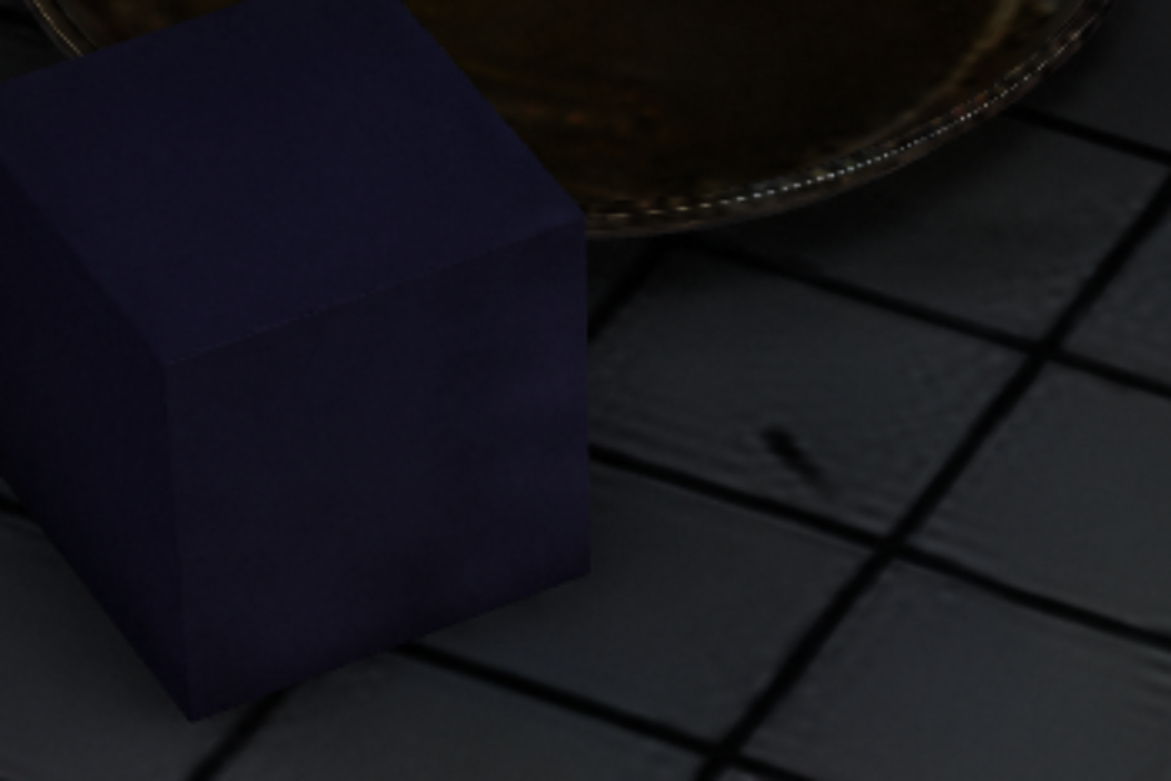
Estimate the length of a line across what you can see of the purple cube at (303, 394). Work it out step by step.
Real span ≈ 7.2 cm
Opposite edges: (180, 24), (389, 650)
Span in pixels = √((389 − 180)² + (650 − 24)²) = 660 px
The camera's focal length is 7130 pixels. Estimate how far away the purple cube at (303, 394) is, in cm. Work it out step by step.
Depth = focal length × real span ÷ span in pixels = 7130 × 7.2 ÷ 660 = 77.8 cm
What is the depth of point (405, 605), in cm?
78.1
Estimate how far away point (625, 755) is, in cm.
77.2
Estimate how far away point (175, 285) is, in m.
0.75
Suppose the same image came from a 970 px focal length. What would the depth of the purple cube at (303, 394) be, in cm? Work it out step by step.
Depth = focal length × real span ÷ span in pixels = 970 × 7.2 ÷ 660 = 10.6 cm
